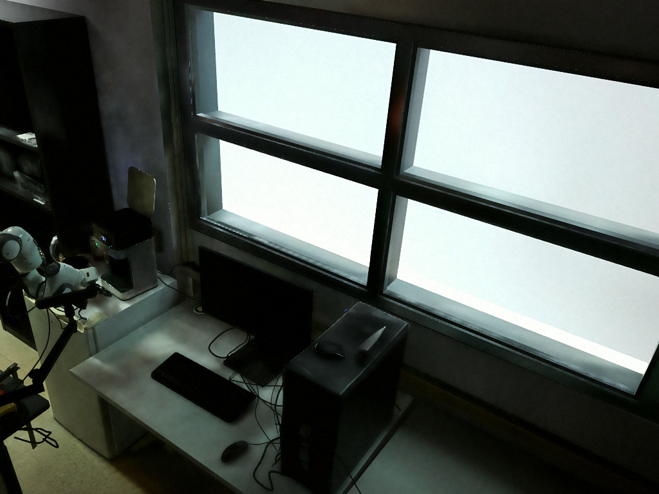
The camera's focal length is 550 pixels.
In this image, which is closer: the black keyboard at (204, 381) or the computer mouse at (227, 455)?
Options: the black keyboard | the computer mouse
the computer mouse
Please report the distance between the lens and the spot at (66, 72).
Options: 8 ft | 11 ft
8 ft
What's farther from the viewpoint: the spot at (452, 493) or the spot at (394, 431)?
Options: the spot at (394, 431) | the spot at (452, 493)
the spot at (394, 431)
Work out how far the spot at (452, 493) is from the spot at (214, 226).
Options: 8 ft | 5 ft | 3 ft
5 ft
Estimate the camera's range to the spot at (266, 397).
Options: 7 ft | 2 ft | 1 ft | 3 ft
7 ft
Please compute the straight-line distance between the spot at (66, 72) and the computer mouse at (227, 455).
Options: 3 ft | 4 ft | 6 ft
6 ft
